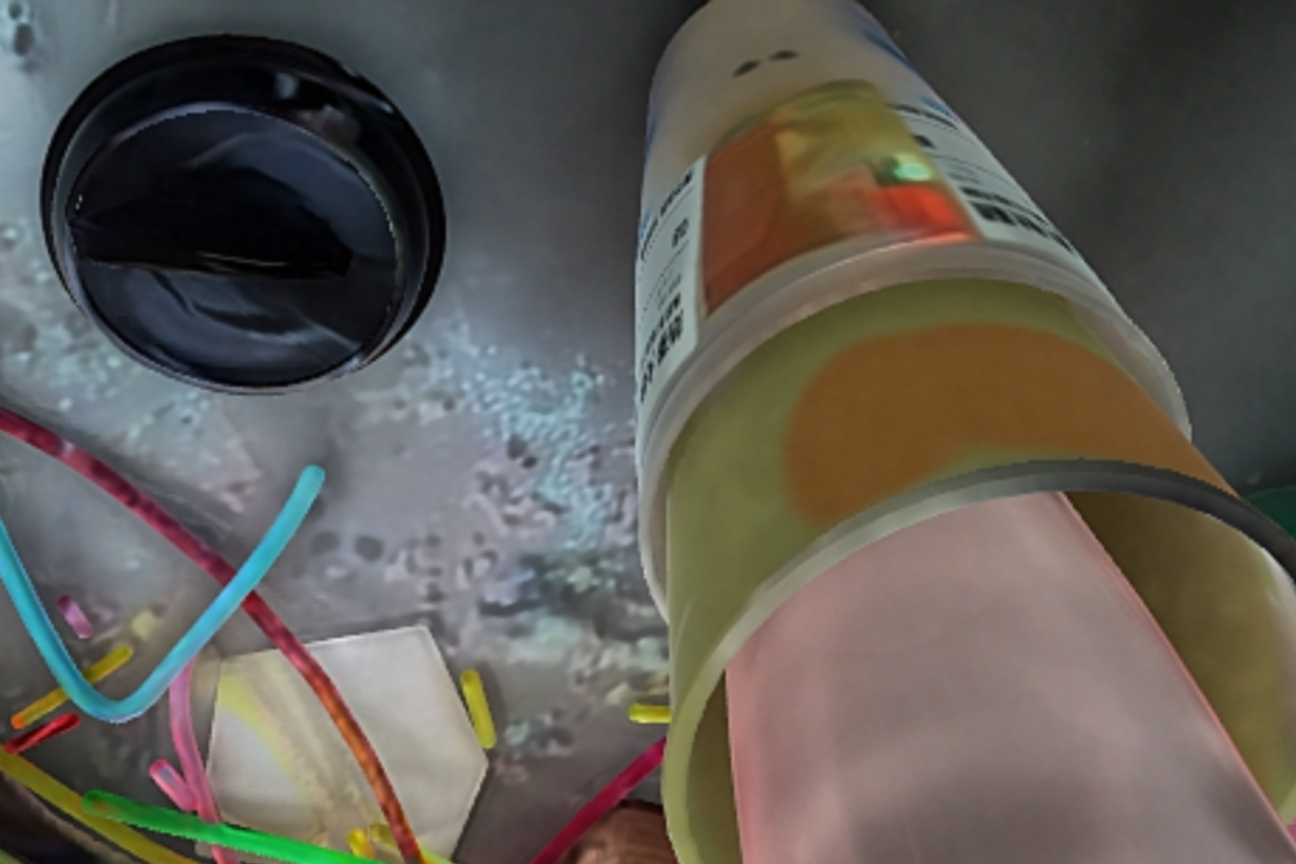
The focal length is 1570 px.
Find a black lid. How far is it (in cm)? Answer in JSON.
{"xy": [295, 241], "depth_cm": 34.8}
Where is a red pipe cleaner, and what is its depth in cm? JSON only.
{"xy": [622, 777], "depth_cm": 47.7}
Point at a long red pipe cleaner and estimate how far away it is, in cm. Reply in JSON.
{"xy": [145, 512], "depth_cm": 40.2}
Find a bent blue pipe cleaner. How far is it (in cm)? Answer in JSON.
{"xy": [247, 580], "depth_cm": 40.3}
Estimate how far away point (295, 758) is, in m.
0.458
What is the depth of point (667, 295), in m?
0.249
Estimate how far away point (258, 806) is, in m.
0.466
